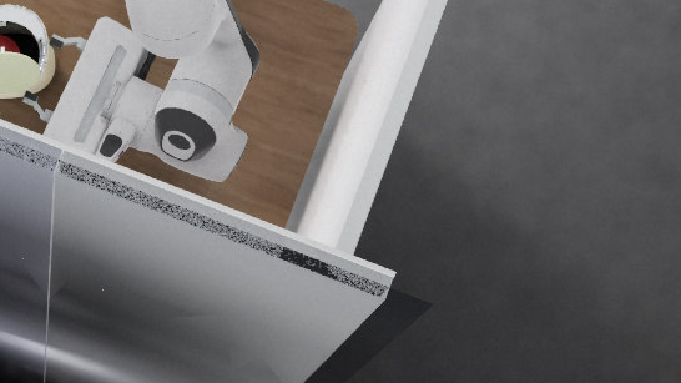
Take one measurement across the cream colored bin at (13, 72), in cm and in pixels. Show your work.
Real span ≈ 12.7 cm
Opposite edges: (6, 5), (6, 98)
Span in pixels = 98 − 5 = 93 px
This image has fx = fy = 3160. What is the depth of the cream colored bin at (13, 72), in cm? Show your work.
Depth = focal length × real span ÷ span in pixels = 3160 × 12.7 ÷ 93 = 431.5 cm
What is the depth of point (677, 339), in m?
5.09
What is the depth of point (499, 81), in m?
5.17
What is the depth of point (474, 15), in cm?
519.9
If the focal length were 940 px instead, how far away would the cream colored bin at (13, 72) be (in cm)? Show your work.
Depth = focal length × real span ÷ span in pixels = 940 × 12.7 ÷ 93 = 128.4 cm
